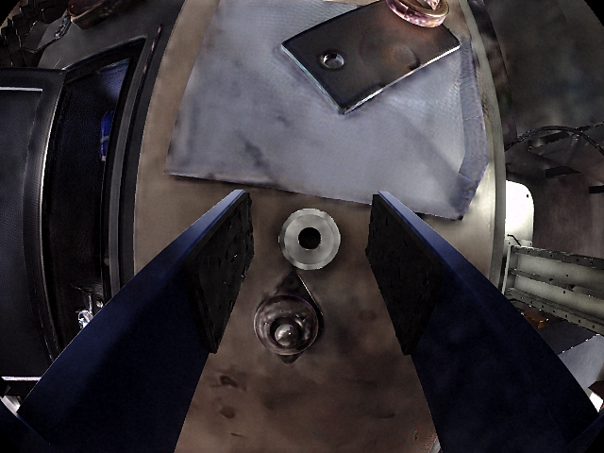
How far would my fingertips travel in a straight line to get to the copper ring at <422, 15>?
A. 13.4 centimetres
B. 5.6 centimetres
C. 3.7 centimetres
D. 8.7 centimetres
A.
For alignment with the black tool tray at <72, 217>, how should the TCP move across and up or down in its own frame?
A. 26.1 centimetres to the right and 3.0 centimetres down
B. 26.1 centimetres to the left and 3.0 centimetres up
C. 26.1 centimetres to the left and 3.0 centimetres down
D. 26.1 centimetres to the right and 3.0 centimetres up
C.
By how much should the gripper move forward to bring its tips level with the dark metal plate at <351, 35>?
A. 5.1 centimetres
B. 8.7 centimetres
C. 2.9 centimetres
A.
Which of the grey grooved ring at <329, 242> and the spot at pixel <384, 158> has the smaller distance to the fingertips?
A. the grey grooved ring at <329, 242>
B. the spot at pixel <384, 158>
A.
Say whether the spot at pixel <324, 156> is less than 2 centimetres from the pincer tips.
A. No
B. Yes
A.
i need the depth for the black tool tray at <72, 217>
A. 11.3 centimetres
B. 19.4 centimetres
B.
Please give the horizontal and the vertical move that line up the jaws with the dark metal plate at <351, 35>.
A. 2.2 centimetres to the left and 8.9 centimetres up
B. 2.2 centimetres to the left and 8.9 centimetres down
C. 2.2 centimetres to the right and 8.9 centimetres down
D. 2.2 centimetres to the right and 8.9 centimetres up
D.
